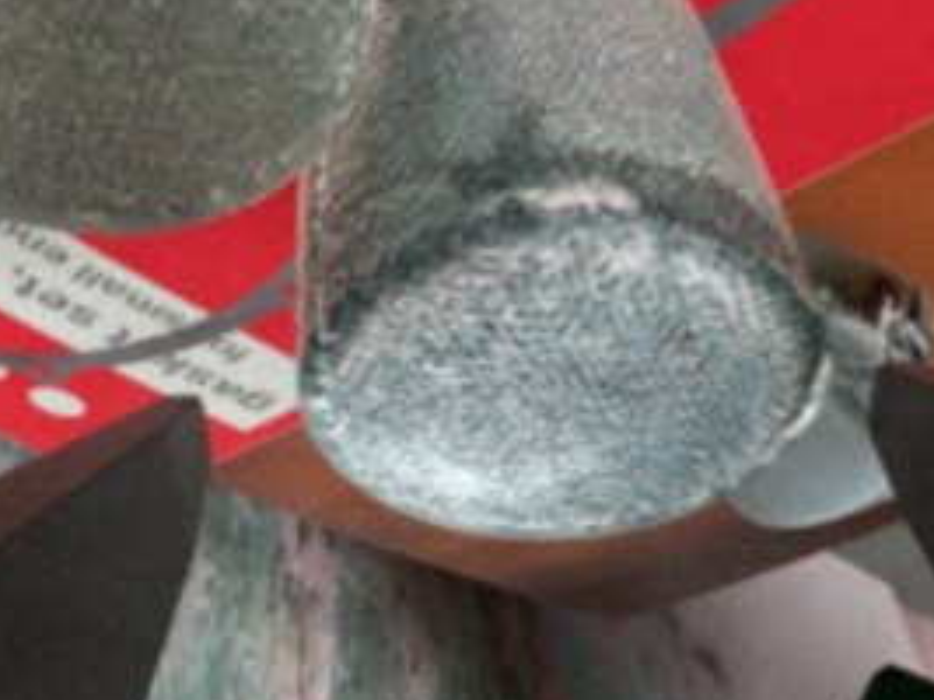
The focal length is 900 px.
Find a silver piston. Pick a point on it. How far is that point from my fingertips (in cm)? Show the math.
Where the fingertips would meet: pixel (550, 425), depth: about 10.9 cm
Silver piston: pixel (599, 281), depth: about 8.4 cm
Ahead = object depth - fingertip depth = 8.4 - 10.9 = -2.5 cm
Right of the fingertips: about 0.2 cm
Down from the fingertips: about -1.9 cm
Straight-line distance = sqrt(ahead^2 + right^2 + down^2) = sqrt((-2.5)^2 + 0.2^2 + (-1.9)^2) = 3.1 cm
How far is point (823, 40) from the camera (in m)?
0.136
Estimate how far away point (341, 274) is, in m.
0.091
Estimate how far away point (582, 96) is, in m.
0.093
